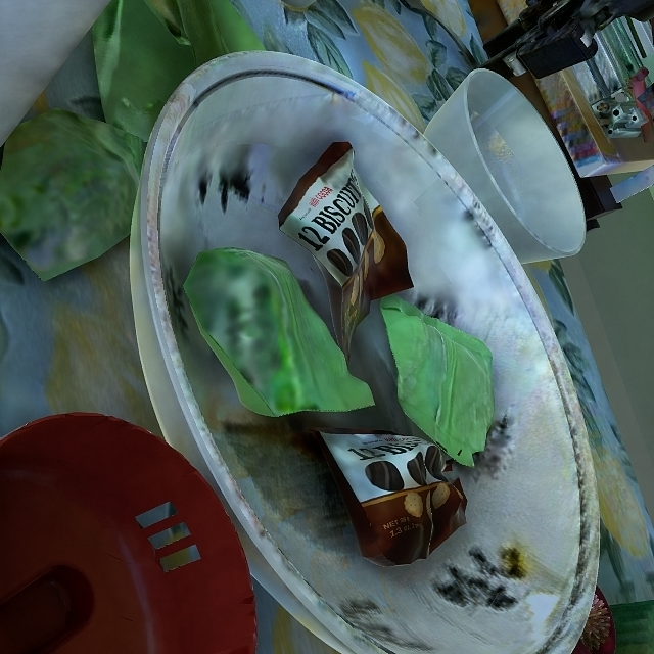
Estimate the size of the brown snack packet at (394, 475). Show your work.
Real size ≈ 6.9 cm
Endpoints: (374, 430), (429, 554)
Apparent size = sqrt((429 - 374)^2 + (554 - 430)^2) = 136 px
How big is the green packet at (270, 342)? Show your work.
Real size ≈ 8.7 cm
Endpoints: (209, 250), (315, 410)
Apparent size = sqrt((315 - 209)^2 + (410 - 250)^2) = 192 px
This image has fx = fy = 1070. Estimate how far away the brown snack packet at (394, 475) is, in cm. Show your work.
Depth = focal length * real size / apparent size = 1070 * 6.9 / 136 = 54.3 cm
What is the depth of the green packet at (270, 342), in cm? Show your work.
Depth = focal length * real size / apparent size = 1070 * 8.7 / 192 = 48.5 cm
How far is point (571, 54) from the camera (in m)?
0.816
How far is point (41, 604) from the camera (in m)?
0.387
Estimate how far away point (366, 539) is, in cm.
50.1
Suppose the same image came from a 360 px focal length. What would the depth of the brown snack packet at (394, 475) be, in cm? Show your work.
Depth = focal length * real size / apparent size = 360 * 6.9 / 136 = 18.3 cm
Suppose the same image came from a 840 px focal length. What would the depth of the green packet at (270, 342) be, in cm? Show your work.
Depth = focal length * real size / apparent size = 840 * 8.7 / 192 = 38.1 cm
